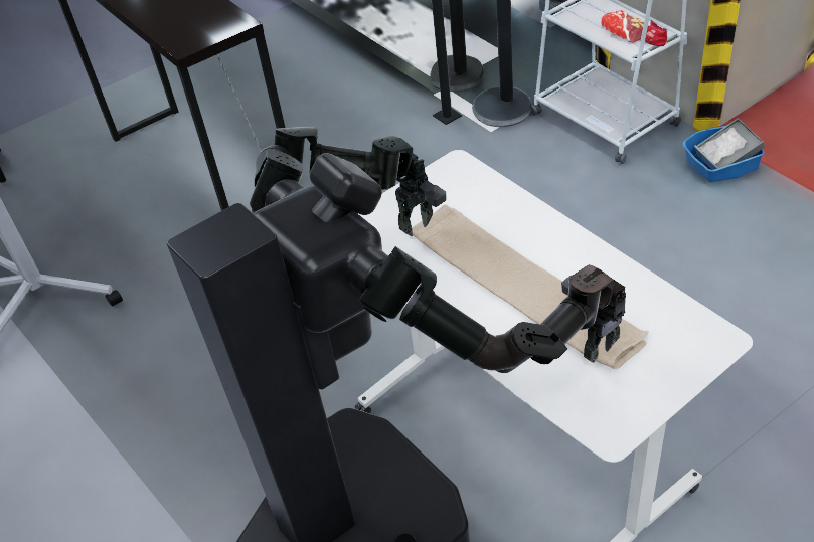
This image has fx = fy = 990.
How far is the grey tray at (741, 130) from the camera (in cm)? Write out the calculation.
True size: about 23.5 cm
Opposite edges: (705, 162), (753, 131)
Size in pixels = sqrt((753 - 705)^2 + (162 - 131)^2) = 57 px
Depth = focal length * true size / size in pixels = 990 * 23.5 / 57 = 408.2 cm
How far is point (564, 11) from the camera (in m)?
4.339
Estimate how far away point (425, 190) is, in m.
2.722
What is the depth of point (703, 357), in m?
2.616
